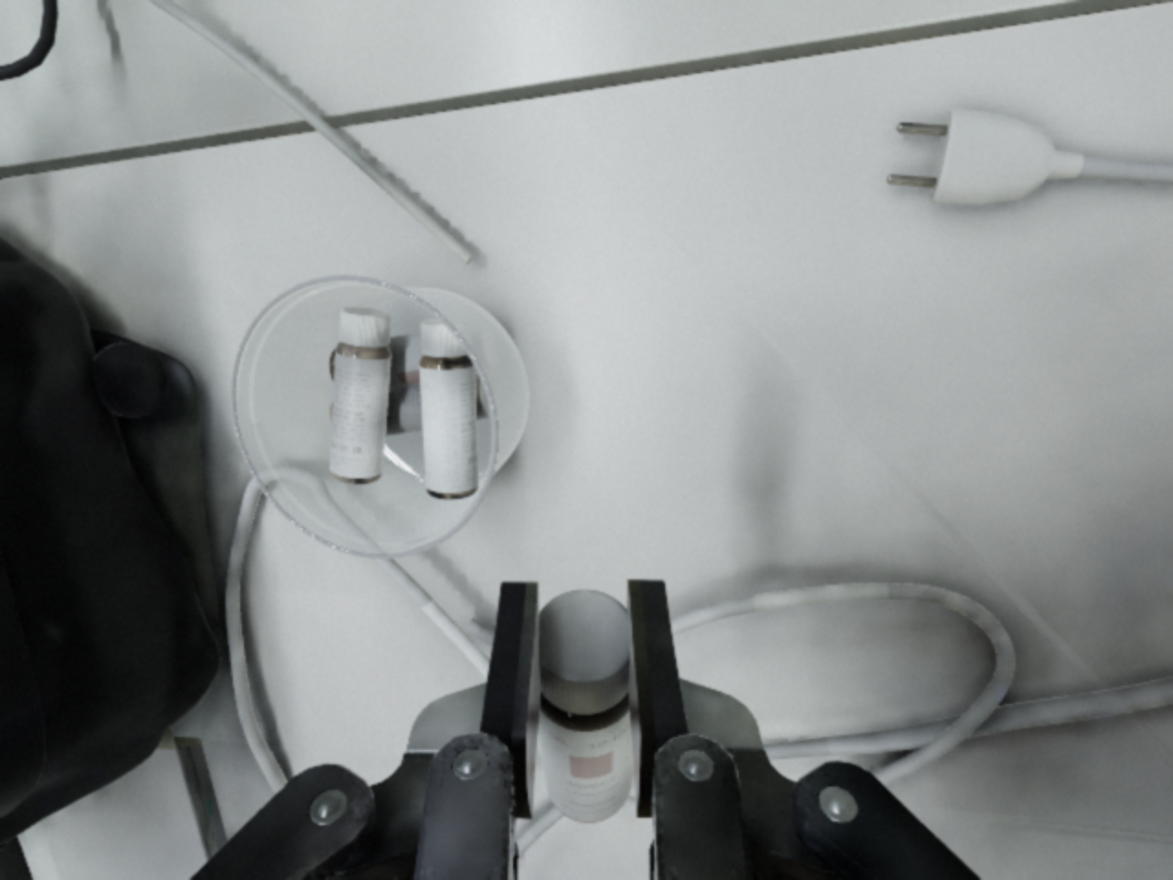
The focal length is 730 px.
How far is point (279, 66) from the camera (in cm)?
33.3
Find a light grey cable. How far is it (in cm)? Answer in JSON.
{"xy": [1005, 151], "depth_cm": 27.1}
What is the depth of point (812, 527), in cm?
34.2
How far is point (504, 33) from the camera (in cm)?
31.1
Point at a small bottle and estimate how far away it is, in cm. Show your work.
Pixel: (449, 459)
Endpoints: (421, 410), (476, 408)
Span in pixels = √((476 − 421)² + (410 − 408)²) = 55 px
Actual span ≈ 2.3 cm
Distance = focal length × actual span ÷ span in pixels = 730 × 2.3 ÷ 55 = 30.5 cm
